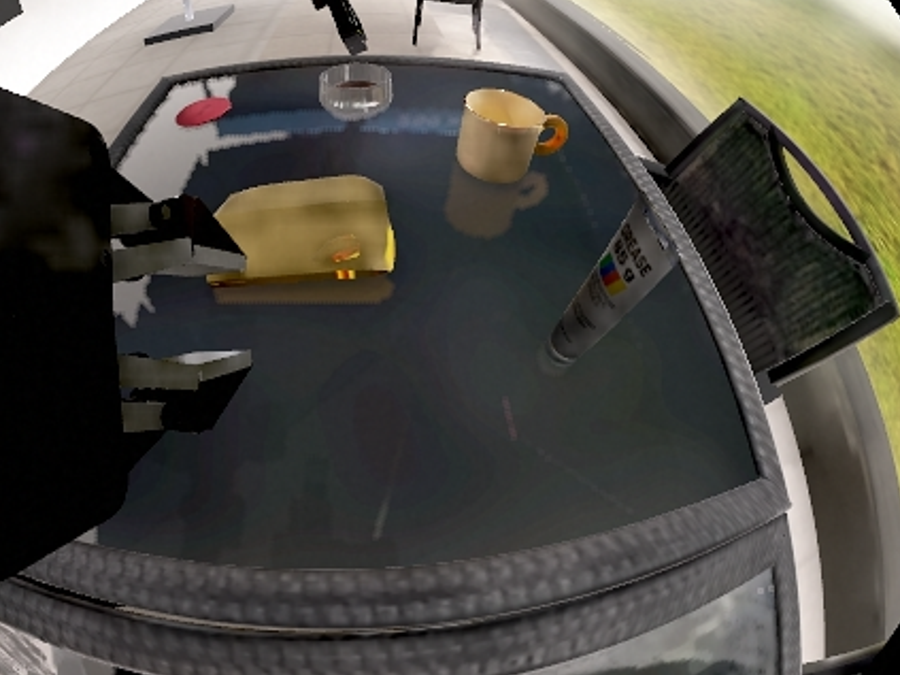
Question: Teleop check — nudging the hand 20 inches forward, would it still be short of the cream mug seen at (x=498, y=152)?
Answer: No

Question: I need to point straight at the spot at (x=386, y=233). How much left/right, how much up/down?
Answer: 1.5 inches right and 2.5 inches up in the end effector's frame.

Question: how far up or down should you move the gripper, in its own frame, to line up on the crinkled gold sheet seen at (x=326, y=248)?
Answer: The up/down move of the end effector in its own frame that lines it up with the crinkled gold sheet seen at (x=326, y=248) is 1.9 inches up.

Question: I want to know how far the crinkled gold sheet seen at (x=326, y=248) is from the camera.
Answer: About 13.3 inches from the camera.

